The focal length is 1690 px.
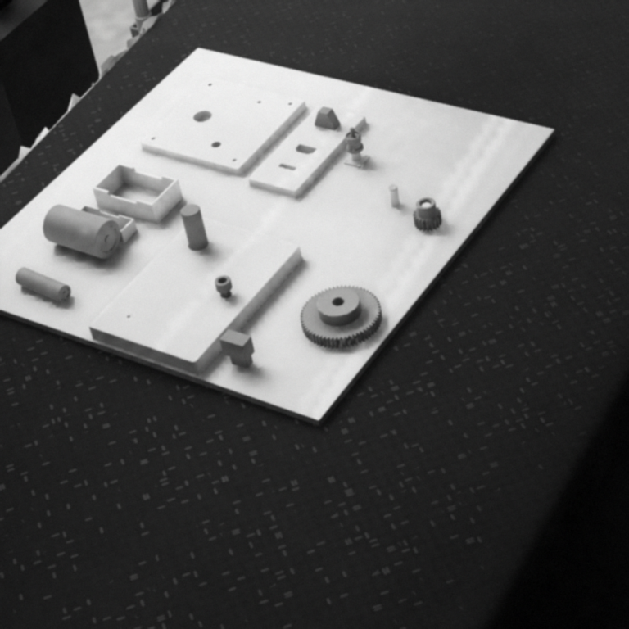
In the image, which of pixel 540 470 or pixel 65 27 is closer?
pixel 540 470

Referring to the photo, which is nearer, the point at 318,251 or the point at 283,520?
the point at 283,520

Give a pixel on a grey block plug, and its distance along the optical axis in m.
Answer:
(243, 344), 1.267 m

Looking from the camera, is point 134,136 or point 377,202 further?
point 134,136

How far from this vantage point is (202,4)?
1.712 meters

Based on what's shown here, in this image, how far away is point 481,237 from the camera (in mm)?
1371

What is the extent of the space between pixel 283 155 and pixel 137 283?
19.7cm

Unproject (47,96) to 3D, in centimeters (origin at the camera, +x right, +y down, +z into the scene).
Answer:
(-28.6, -23.4, 181.0)

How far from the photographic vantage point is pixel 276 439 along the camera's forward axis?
123.3 cm

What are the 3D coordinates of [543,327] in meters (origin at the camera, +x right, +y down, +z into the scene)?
(0.173, 0.010, 1.277)

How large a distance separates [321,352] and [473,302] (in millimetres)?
127

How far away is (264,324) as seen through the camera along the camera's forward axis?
1.320 metres

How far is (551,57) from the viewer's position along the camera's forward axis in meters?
1.549

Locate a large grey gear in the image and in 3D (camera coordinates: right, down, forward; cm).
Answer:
(341,305), at (2.0, -0.7, 129.2)

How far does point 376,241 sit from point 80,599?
40.1cm

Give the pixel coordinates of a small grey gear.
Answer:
[432, 213]

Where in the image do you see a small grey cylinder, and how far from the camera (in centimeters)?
(52, 291), 137.1 centimeters

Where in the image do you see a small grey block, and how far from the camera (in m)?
(325, 122), 1.486 m

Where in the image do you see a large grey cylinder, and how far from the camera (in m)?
[79, 237], 1.400 m

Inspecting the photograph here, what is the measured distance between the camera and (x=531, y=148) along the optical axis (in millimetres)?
1439

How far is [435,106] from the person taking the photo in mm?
1507

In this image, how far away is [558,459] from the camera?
3.850ft

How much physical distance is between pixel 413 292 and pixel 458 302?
0.036m
